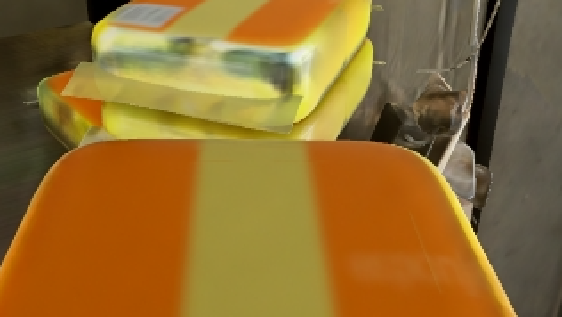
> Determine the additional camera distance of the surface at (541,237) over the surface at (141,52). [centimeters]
79.5 cm
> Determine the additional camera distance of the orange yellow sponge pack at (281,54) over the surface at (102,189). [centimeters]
9.4 cm
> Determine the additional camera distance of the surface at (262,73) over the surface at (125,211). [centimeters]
10.0 cm
